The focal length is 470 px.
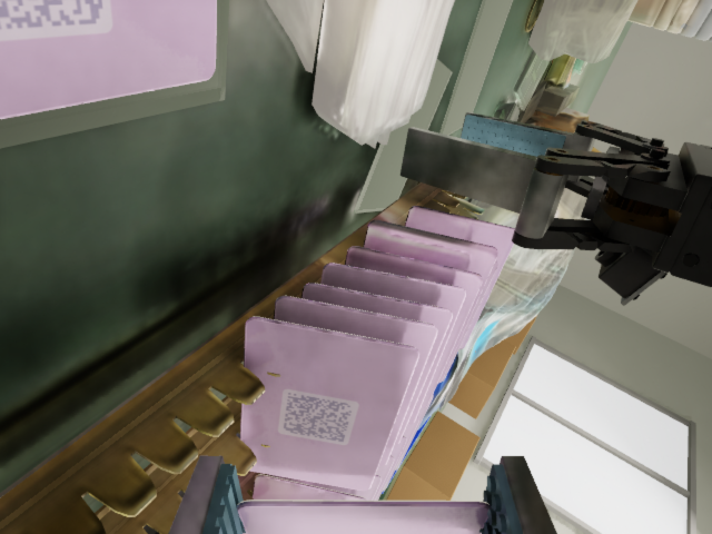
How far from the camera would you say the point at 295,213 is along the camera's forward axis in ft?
0.685

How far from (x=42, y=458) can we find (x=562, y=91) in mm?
650

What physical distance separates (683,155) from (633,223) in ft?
0.220

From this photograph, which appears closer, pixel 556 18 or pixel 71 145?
pixel 71 145

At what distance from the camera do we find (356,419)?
16.6 cm

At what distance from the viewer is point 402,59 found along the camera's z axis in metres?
0.178

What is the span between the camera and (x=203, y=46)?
12.1cm

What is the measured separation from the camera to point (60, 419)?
0.146 m

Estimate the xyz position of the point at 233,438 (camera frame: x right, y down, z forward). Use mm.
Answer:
(-47, 65, 179)

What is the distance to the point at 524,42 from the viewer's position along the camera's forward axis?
40.7 cm

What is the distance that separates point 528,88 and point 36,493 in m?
0.515

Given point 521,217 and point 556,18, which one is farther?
point 556,18

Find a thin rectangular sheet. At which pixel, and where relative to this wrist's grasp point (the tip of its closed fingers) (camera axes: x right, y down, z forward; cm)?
(59,126), offset (-6.4, -7.9, -0.6)

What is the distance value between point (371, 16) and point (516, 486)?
0.464ft

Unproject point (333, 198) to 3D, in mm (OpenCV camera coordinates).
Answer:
(-11, -34, 234)

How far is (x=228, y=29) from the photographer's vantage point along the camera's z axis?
129 mm

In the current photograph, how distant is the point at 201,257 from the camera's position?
167 millimetres
